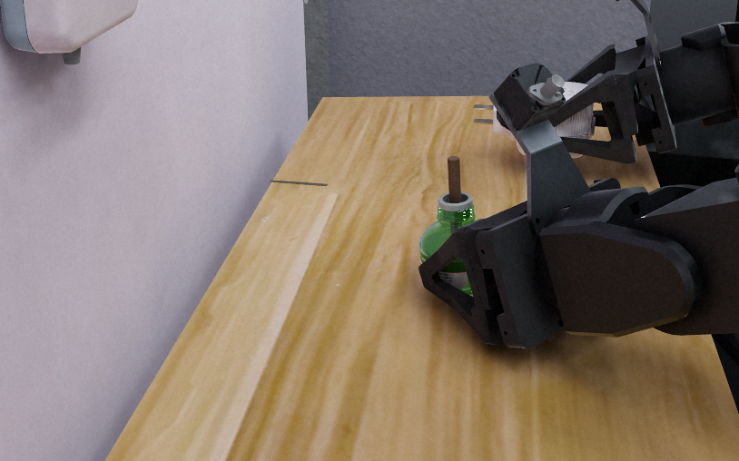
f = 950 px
depth of the point at 269,164
Answer: 37.5 inches
depth of the point at 499,158
Answer: 31.2 inches
depth of the point at 133,452
Answer: 18.0 inches
depth of the point at 398,189
Answer: 29.2 inches
depth of the point at 123,347
Answer: 21.4 inches
